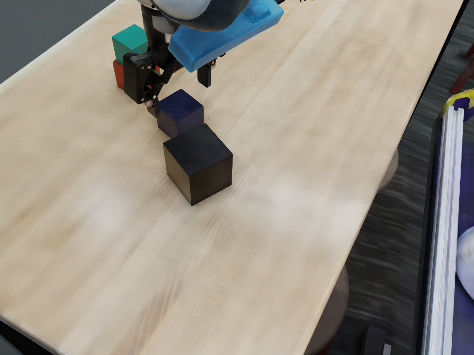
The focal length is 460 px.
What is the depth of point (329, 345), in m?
1.083
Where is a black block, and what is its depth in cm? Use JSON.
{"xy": [190, 172], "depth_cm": 56.3}
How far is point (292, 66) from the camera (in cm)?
80.6
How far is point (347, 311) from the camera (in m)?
1.589
